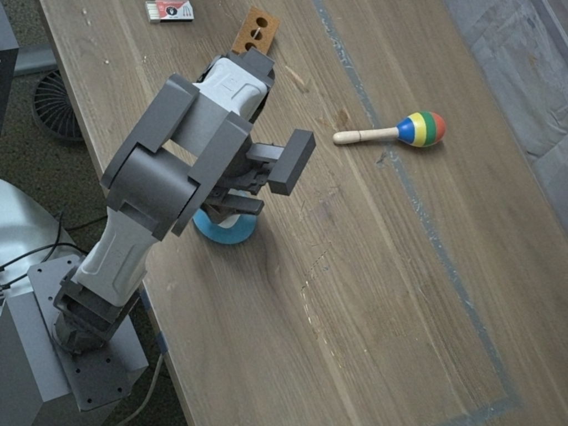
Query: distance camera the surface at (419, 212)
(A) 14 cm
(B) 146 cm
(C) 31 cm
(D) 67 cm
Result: (B)
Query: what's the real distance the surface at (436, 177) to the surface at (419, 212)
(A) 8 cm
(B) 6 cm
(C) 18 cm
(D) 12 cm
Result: (A)
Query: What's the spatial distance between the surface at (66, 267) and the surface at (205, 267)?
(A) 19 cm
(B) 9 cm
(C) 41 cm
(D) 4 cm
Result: (A)
